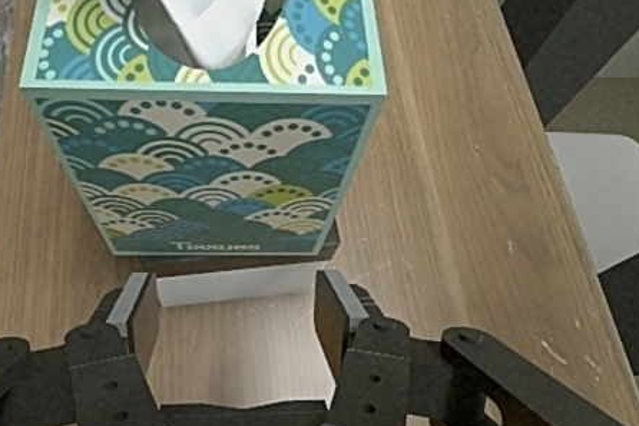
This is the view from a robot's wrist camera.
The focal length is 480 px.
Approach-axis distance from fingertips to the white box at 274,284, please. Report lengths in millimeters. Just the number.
157

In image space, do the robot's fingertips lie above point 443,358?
yes

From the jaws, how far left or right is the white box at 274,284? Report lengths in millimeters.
27 to the right

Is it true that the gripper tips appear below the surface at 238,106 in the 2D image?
yes

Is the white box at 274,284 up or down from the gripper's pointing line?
down

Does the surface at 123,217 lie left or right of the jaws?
left

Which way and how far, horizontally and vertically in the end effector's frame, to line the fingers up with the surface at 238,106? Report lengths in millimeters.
2 to the right and 59 up

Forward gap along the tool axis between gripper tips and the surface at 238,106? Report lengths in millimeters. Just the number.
19

